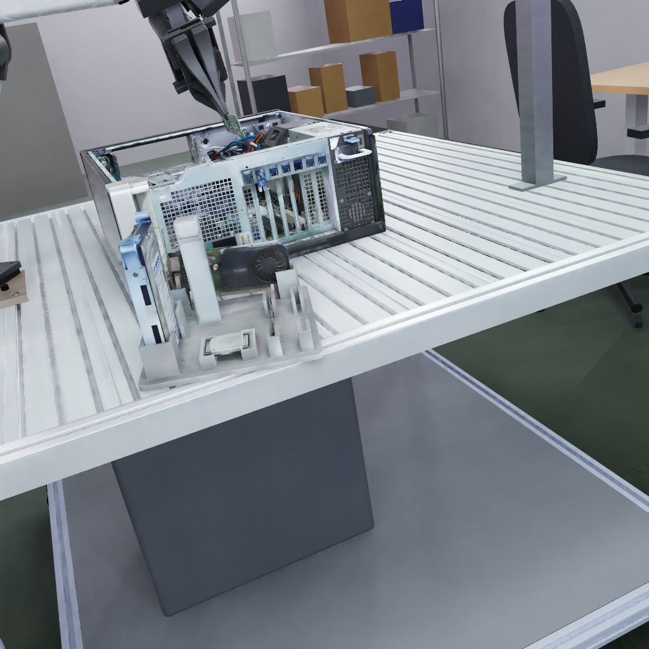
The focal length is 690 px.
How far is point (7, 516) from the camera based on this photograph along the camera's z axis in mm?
2002

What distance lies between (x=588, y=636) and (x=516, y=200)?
2.487ft

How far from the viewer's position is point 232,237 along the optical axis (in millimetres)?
1067

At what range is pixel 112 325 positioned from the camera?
0.97m

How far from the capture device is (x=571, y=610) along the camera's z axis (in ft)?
4.05

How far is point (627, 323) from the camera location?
2.48 metres

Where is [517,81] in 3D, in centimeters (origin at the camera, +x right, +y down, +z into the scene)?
(70.0, -88.2, 251.1)

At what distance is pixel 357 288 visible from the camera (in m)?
0.96

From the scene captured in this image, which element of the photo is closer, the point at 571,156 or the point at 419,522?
the point at 419,522

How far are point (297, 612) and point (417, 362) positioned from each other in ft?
3.25

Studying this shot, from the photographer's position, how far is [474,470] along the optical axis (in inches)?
64.27

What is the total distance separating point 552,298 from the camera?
2.935 feet

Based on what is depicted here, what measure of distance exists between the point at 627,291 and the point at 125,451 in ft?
7.20

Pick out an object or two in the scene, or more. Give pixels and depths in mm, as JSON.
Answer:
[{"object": "grey parts holder", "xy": [286, 303], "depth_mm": 922}, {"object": "silver processor", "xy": [229, 344], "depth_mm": 795}, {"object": "hard drive", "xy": [144, 282], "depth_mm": 743}]

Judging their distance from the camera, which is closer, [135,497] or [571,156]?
[135,497]

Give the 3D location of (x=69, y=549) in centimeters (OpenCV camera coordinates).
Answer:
(-59.0, 52.0, 160.1)

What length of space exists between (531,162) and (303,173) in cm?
43.4

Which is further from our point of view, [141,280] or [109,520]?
[109,520]
